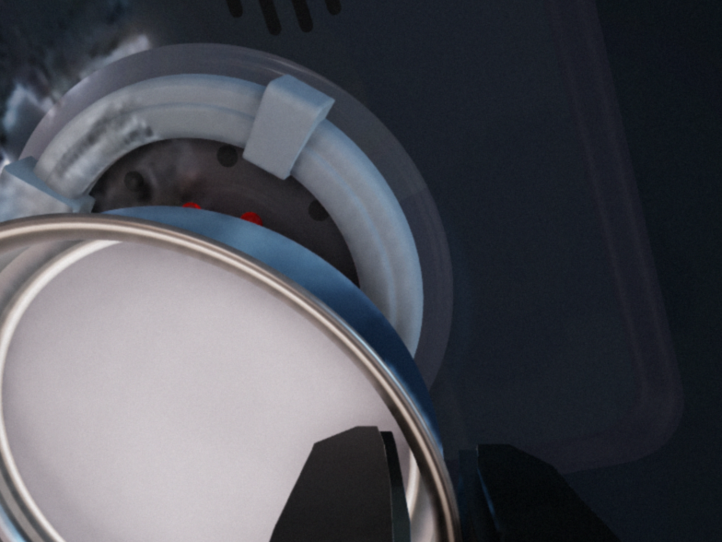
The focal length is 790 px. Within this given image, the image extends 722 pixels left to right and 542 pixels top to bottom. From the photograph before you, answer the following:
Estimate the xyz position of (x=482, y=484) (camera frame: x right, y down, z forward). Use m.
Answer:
(0.017, 0.029, 0.109)

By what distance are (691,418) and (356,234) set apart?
0.069m

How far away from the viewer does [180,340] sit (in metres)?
0.134

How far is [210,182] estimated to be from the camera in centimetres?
14.6

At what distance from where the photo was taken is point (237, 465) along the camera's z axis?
0.140 metres

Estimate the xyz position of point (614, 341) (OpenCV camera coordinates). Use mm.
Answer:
(46, 13, 144)

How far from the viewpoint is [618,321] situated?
143 mm

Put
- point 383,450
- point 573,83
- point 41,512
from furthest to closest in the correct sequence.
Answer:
1. point 41,512
2. point 573,83
3. point 383,450

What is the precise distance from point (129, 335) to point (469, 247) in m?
0.062

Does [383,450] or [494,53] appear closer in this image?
[383,450]

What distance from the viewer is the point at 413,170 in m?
0.141

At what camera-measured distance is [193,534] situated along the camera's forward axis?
0.481 feet

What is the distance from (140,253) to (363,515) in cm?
6.0

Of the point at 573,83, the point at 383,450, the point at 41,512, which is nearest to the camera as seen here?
the point at 383,450

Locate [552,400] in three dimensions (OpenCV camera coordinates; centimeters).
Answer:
(3.6, 2.5, 15.0)

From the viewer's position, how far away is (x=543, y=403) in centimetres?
15.0

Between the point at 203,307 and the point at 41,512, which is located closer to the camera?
the point at 203,307

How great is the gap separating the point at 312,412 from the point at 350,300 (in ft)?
0.093

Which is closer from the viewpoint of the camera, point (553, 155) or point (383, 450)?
point (383, 450)

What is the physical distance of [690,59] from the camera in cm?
12.5

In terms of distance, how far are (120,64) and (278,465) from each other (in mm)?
78

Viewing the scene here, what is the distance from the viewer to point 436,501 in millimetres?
103

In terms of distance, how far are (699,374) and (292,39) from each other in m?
0.093
